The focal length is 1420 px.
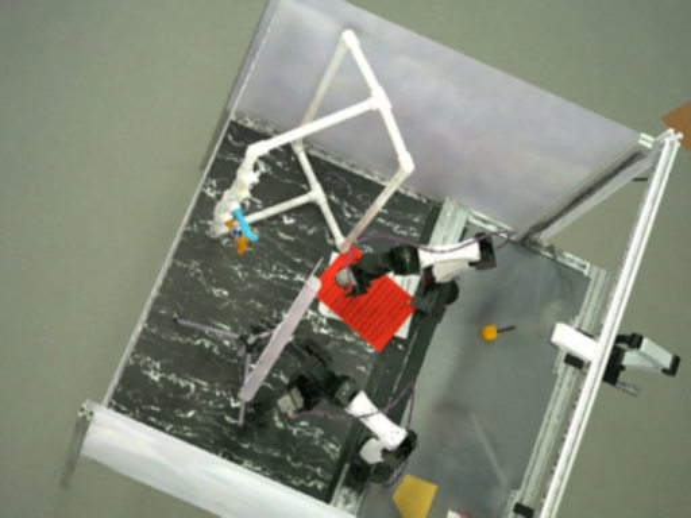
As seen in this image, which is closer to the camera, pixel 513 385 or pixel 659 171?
pixel 659 171

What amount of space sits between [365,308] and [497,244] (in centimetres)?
50.5

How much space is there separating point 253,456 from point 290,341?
0.369 meters

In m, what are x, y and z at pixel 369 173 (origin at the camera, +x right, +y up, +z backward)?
(0.078, 0.281, -4.652)

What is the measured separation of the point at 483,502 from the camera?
4.428 metres

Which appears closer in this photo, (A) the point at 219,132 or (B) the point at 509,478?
(B) the point at 509,478

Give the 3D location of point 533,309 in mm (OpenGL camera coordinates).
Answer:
(613, -165, -4618)

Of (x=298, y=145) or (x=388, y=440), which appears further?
(x=298, y=145)

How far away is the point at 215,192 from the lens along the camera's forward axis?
4479 millimetres

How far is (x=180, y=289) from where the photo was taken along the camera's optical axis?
172.42 inches

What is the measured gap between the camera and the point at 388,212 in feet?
15.048

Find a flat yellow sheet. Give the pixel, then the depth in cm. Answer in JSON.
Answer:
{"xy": [415, 499], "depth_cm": 437.9}

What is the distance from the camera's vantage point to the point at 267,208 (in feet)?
14.692

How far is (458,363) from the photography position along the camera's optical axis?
4518mm

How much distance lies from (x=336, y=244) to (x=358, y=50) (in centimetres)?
94.4

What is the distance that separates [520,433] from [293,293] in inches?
33.41

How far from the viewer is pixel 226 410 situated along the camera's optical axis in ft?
14.172

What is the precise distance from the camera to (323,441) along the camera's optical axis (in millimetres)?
4361
